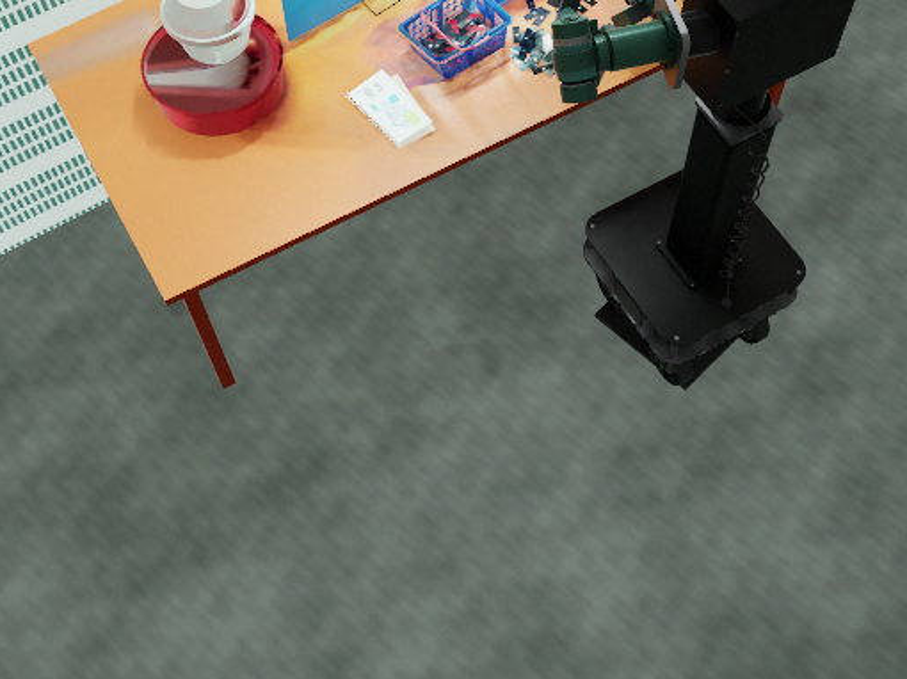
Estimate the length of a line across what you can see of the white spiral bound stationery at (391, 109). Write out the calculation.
Physical size ~ 12.1 cm
Edge pixels: (373, 123), (412, 96)
Size in the image = sqrt((412 - 373)**2 + (123 - 96)**2) = 47 px
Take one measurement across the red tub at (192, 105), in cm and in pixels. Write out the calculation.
Physical size ~ 34.5 cm
Edge pixels: (145, 86), (282, 70)
Size in the image = sqrt((282 - 145)**2 + (86 - 70)**2) = 138 px
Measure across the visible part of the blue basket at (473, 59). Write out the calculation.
Physical size ~ 26.0 cm
Edge pixels: (416, 53), (499, 5)
Size in the image = sqrt((499 - 416)**2 + (53 - 5)**2) = 96 px
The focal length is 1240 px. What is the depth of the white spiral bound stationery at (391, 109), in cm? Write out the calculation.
Distance = focal length * physical size / size in the image = 1240 * 12.1 / 47 = 319.2 cm
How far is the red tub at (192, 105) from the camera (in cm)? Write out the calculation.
Distance = focal length * physical size / size in the image = 1240 * 34.5 / 138 = 310.0 cm
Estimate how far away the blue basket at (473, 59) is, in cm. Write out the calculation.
Distance = focal length * physical size / size in the image = 1240 * 26.0 / 96 = 335.8 cm
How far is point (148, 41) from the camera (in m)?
3.133
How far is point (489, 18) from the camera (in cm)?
325.5
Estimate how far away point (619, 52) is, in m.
2.415
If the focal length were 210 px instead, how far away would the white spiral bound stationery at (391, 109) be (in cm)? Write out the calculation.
Distance = focal length * physical size / size in the image = 210 * 12.1 / 47 = 54.1 cm
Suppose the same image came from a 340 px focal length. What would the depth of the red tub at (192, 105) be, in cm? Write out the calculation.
Distance = focal length * physical size / size in the image = 340 * 34.5 / 138 = 85.0 cm
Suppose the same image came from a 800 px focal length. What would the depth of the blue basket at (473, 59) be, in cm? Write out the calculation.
Distance = focal length * physical size / size in the image = 800 * 26.0 / 96 = 216.7 cm
